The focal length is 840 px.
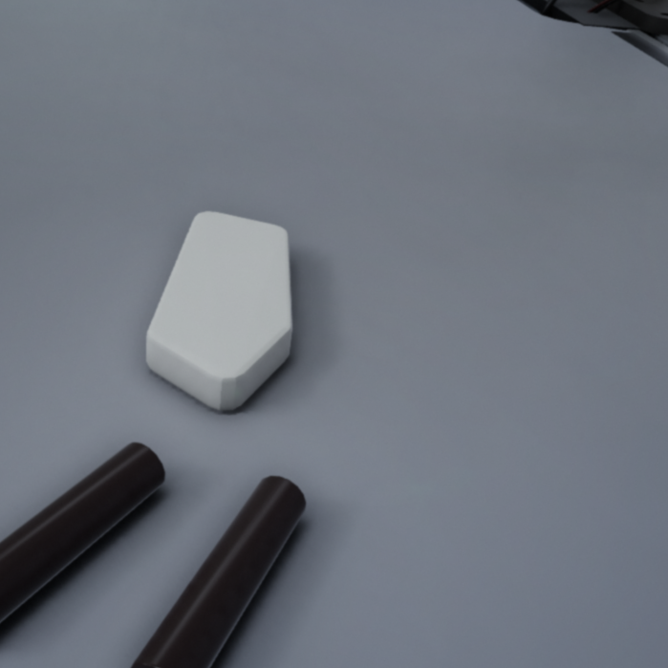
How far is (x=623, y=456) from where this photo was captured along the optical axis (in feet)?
0.62

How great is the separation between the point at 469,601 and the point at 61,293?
12.5cm

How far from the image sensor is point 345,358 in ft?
0.68

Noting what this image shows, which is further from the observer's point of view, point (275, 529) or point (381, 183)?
point (381, 183)

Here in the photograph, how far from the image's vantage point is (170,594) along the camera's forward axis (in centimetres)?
14.4

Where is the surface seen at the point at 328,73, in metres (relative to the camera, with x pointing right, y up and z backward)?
(-0.003, 0.119, -0.379)

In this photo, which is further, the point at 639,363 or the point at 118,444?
the point at 639,363

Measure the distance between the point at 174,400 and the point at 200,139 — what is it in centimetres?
14.4

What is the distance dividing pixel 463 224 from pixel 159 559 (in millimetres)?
164

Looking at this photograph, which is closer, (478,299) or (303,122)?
(478,299)

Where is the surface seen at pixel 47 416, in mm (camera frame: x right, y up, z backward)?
(-60, -17, -175)

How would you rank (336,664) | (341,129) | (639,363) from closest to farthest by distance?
(336,664) < (639,363) < (341,129)

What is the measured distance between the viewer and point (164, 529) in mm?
155

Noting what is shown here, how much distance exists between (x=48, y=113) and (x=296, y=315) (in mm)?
145

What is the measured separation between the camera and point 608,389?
21.0 centimetres

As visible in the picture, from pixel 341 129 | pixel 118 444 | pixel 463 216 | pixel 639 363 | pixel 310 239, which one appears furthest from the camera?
pixel 341 129

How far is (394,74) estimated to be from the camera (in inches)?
15.40

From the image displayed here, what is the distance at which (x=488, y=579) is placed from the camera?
0.16m

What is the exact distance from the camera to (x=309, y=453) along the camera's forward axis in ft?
0.58

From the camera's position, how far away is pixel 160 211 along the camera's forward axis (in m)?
0.25

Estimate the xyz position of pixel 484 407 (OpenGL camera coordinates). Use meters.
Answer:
(0.036, -0.017, -0.198)

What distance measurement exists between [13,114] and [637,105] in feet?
0.93

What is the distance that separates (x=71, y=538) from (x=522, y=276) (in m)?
0.16
